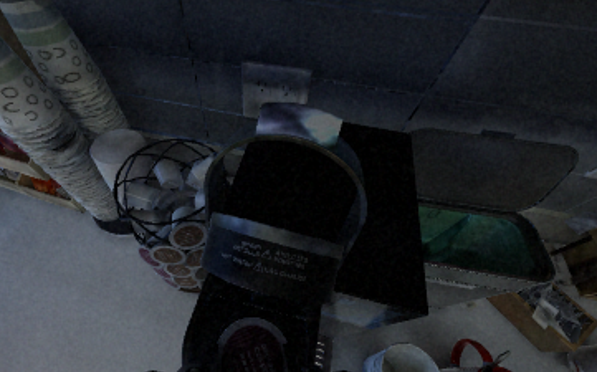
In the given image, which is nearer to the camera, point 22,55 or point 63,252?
point 22,55

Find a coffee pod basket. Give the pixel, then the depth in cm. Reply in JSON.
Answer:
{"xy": [169, 174], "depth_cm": 38.5}

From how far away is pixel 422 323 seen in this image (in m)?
0.537

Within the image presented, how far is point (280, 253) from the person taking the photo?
5.74 inches

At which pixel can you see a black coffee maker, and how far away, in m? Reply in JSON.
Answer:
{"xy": [303, 250], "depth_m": 0.150}

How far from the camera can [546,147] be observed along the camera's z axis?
0.408m

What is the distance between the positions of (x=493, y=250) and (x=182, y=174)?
0.572 m

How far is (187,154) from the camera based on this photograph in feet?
2.048

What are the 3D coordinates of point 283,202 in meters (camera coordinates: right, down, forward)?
(-0.022, 0.020, 0.265)

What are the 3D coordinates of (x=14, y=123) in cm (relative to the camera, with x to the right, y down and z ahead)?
(-39.7, -8.7, 28.1)

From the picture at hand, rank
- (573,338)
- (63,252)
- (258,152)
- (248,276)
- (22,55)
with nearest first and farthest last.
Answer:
(248,276) → (258,152) → (22,55) → (63,252) → (573,338)

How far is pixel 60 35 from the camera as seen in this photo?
0.306m

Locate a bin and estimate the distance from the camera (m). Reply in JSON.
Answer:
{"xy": [465, 167], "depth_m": 0.423}

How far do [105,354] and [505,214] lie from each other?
29.37 inches

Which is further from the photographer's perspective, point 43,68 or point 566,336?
point 566,336

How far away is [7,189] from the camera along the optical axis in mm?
526

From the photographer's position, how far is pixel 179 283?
0.411 metres

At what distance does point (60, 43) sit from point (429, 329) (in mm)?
803

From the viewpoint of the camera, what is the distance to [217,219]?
0.538 ft

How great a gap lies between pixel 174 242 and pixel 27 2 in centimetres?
35.1
